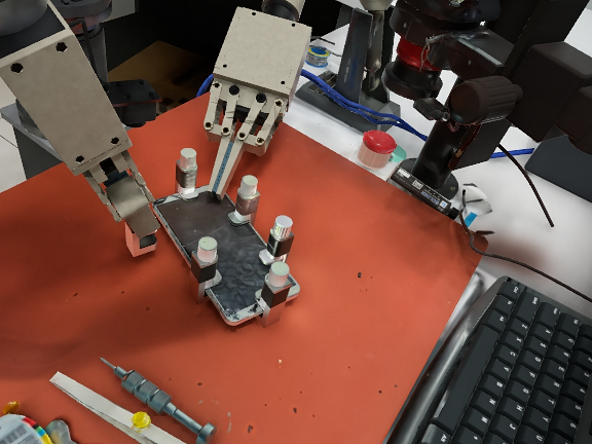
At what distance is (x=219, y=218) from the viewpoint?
17.93 inches

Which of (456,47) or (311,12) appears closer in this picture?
(456,47)

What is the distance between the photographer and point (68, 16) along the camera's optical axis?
1.640 ft

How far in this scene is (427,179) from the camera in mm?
587

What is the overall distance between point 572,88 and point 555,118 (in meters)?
0.026

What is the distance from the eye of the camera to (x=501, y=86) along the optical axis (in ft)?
1.252

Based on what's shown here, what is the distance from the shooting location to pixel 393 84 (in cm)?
50.5

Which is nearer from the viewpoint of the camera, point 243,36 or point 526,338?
point 526,338

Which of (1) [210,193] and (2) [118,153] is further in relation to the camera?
(1) [210,193]

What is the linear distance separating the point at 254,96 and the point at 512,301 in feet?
1.061

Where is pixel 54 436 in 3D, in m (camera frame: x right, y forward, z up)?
(-0.162, 0.307, -0.143)

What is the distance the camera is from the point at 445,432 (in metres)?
0.362

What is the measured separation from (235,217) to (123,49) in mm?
1737

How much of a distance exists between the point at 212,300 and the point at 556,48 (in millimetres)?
350

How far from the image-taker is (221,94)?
1.550 feet

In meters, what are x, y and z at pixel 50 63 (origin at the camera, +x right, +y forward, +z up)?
(-0.121, 0.226, 0.078)

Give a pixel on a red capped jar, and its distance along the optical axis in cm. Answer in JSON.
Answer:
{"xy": [366, 155], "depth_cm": 59.8}

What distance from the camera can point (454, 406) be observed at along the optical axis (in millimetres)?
374
